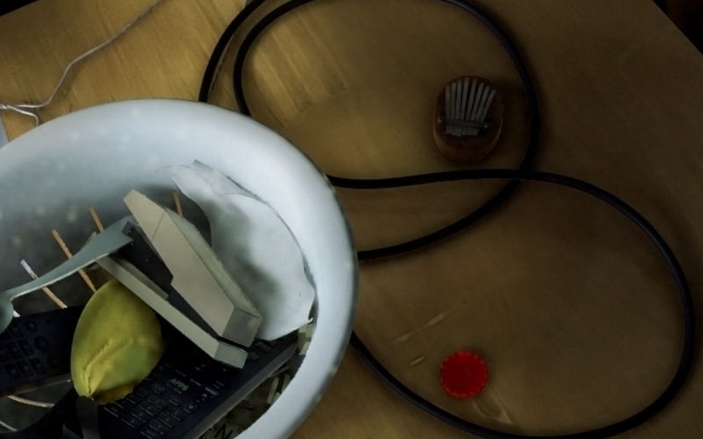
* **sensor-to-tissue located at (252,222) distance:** 75 cm.
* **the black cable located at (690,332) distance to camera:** 78 cm.
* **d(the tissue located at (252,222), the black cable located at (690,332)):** 30 cm.
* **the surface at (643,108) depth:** 89 cm.
